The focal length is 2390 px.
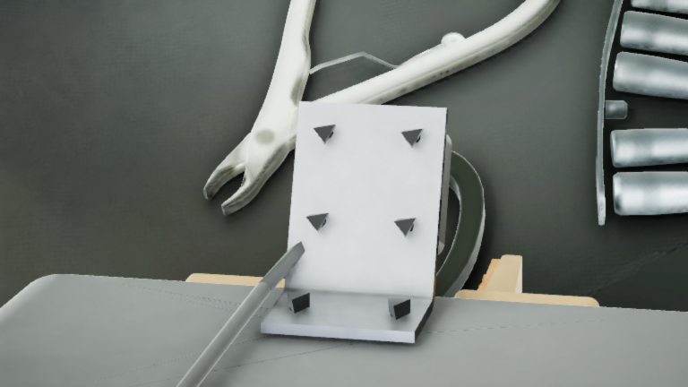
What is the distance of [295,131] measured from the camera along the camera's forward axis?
1.929 feet

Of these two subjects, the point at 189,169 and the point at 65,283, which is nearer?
the point at 65,283

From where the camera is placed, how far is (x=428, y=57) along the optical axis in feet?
1.962

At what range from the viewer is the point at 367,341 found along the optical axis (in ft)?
1.350

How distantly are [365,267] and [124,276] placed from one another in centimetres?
15.8

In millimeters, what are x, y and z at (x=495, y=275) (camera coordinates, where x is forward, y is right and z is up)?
(496, 31, -17)

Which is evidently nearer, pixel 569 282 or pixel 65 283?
pixel 65 283

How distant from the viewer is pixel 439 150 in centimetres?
42.5

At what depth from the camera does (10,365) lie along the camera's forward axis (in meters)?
0.401

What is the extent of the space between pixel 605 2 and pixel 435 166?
198 mm

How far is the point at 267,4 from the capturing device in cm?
61.9

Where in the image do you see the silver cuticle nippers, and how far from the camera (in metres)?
(253, 154), 0.584 metres

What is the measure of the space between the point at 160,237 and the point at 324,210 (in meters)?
0.156

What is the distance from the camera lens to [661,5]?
602 millimetres

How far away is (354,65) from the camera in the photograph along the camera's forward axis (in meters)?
0.605

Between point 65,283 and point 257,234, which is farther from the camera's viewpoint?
point 257,234

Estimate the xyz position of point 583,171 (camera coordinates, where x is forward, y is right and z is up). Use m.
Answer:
(0.581, 0.058, 0.005)

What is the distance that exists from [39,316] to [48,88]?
0.622 ft
